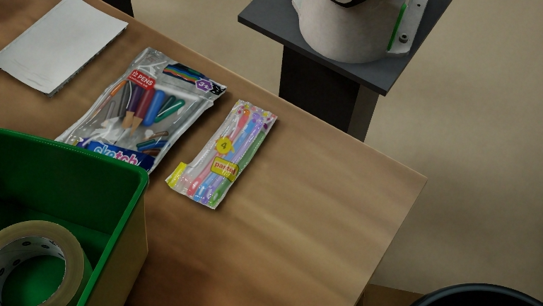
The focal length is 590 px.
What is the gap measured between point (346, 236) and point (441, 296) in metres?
0.130

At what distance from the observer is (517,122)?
1691mm

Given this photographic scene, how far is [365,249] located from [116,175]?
291 mm

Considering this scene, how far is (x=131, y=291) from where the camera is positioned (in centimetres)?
63.0

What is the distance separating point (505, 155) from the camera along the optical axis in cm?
162.5

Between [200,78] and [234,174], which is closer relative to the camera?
[234,174]

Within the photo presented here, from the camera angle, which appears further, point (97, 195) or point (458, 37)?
point (458, 37)

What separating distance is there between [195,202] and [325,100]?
348 millimetres

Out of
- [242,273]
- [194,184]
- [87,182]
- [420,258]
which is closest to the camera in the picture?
[87,182]

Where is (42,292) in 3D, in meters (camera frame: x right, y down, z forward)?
(-0.240, 0.146, 0.621)

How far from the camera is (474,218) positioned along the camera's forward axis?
151.2 centimetres

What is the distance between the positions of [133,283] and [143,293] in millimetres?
16

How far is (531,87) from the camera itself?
5.797 ft

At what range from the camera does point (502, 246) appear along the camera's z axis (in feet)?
4.827

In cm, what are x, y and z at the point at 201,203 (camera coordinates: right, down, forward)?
(-8.2, 5.9, 69.2)

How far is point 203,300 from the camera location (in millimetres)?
629

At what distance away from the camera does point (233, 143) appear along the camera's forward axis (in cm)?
72.7
